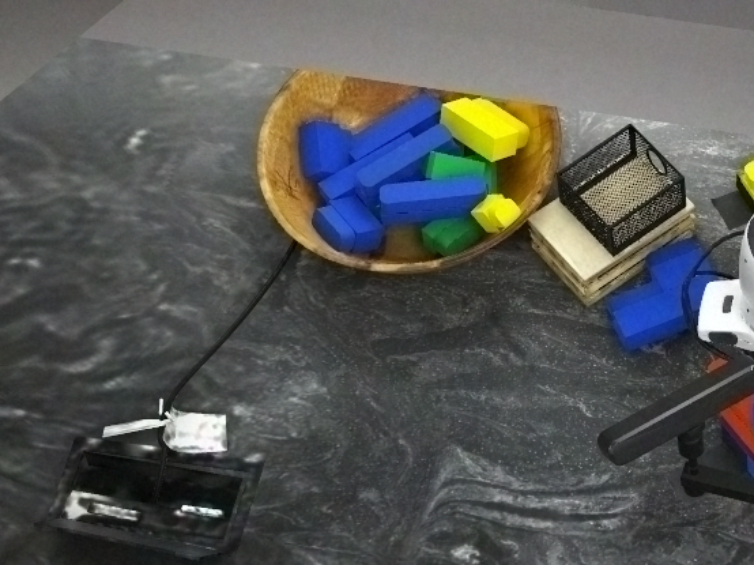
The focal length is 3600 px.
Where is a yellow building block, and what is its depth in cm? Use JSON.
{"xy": [489, 138], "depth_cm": 420.2}
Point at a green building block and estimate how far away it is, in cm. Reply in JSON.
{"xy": [445, 162], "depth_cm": 418.2}
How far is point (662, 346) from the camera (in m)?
4.12
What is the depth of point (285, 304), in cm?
419.5
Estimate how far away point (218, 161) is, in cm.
430.8
